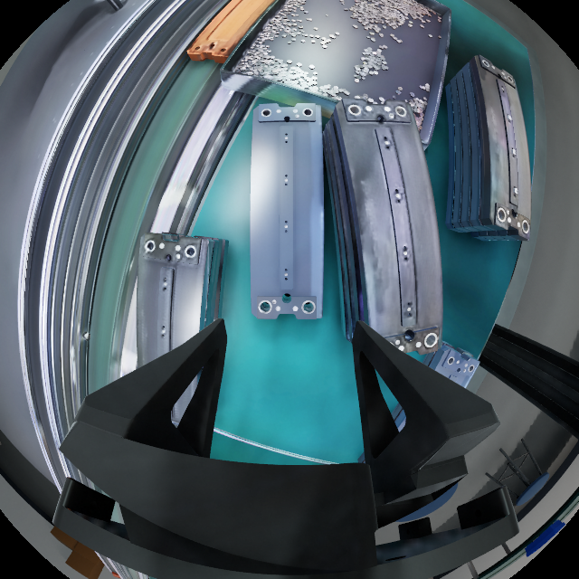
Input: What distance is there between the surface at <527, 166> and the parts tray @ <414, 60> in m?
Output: It's about 0.15 m.
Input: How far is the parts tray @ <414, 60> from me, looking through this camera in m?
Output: It's about 0.16 m away.
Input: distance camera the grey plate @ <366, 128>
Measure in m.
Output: The camera is 0.12 m from the grey plate @ <366, 128>.
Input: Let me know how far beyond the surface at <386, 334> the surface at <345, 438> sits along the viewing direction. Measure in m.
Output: 0.09 m.
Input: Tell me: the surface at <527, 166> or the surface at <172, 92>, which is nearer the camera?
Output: The closer one is the surface at <527, 166>.
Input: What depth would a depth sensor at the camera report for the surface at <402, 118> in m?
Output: 0.12 m from the camera.
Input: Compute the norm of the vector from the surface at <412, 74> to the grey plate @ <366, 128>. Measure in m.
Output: Roughly 0.14 m.
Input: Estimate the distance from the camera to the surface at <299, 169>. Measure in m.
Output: Its depth is about 0.17 m.
